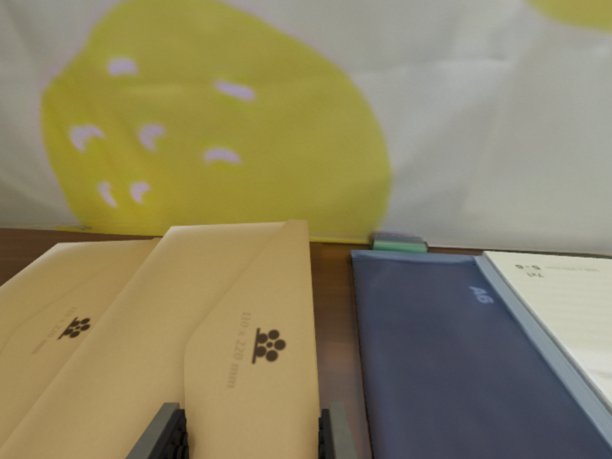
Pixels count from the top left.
1. Is the spot at (269, 431) more distant from the camera than 0.048 m? Answer yes or no.
yes
2. Which of the two, the spot at (49, 261) or the spot at (29, 451), is further from the camera?
the spot at (49, 261)
3. From where the camera stands, is the spot at (215, 400) or the spot at (110, 334) closer?
the spot at (215, 400)
4. In this picture, how far from the camera is the spot at (215, 331)? Round it.
0.12 m
5. What distance separates the spot at (29, 313) from the camera? Round it.
0.17 m
6. If I drew a straight line from the spot at (215, 331) to the spot at (29, 451), how long would it be? Round it.
0.07 m
